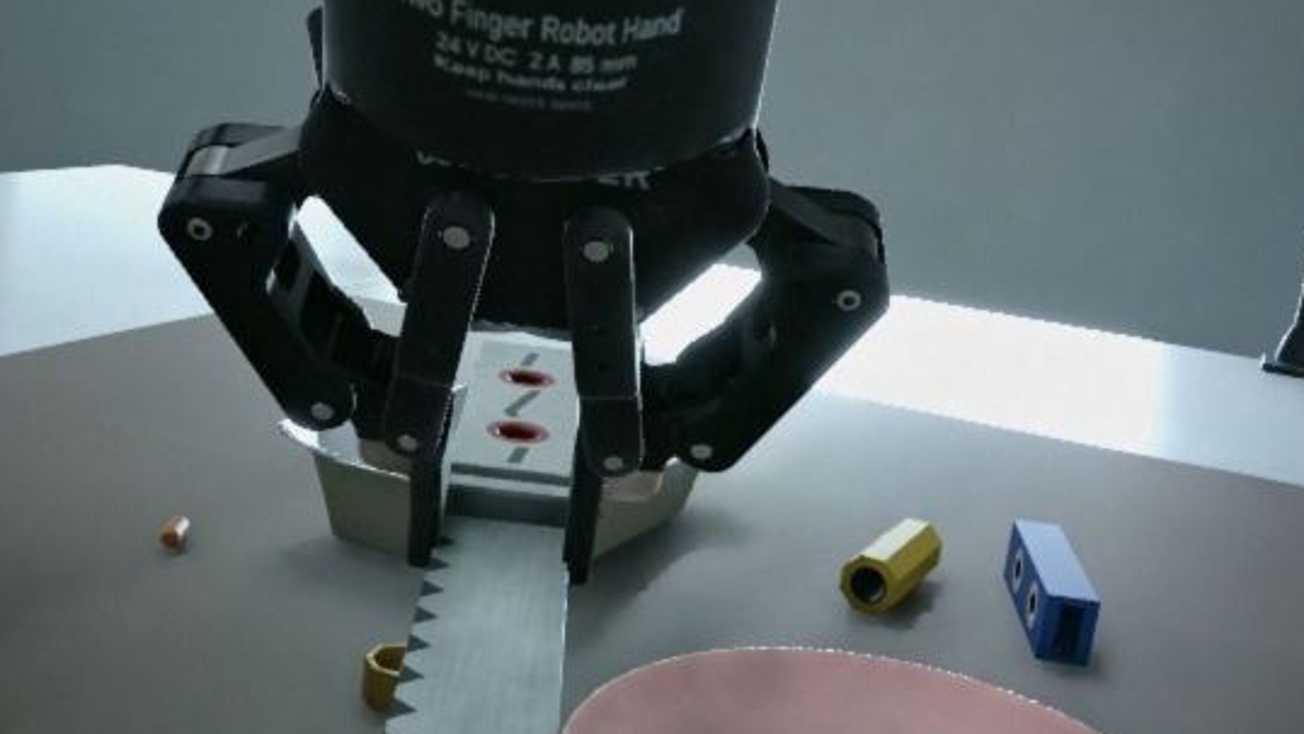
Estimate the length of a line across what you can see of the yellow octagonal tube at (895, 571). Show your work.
True size ≈ 2.7 cm
Opposite edges: (873, 542), (910, 590)
Apparent size = √((910 - 873)² + (590 - 542)²) = 61 px
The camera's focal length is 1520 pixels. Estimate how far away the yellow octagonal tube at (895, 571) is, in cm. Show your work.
Distance = focal length · true size / apparent size = 1520 · 2.7 / 61 = 67.3 cm
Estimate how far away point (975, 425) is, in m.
1.046
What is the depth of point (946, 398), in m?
1.122
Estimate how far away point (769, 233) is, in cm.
27.8
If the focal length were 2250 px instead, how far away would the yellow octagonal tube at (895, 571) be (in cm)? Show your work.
Distance = focal length · true size / apparent size = 2250 · 2.7 / 61 = 99.6 cm
